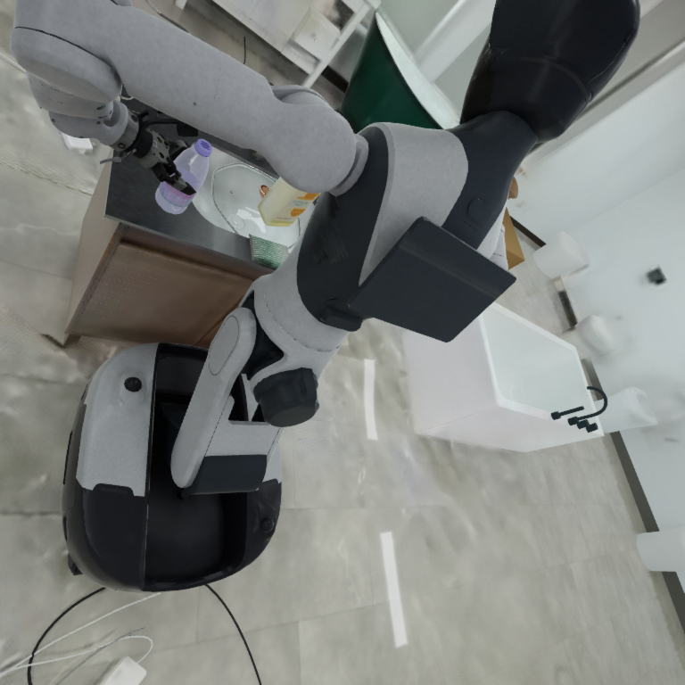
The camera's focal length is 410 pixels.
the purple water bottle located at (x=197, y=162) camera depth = 0.863 metres
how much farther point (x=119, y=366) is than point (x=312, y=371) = 0.290 metres
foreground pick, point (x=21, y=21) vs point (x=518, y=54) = point (x=21, y=21)
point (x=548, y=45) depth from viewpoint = 0.543 metres
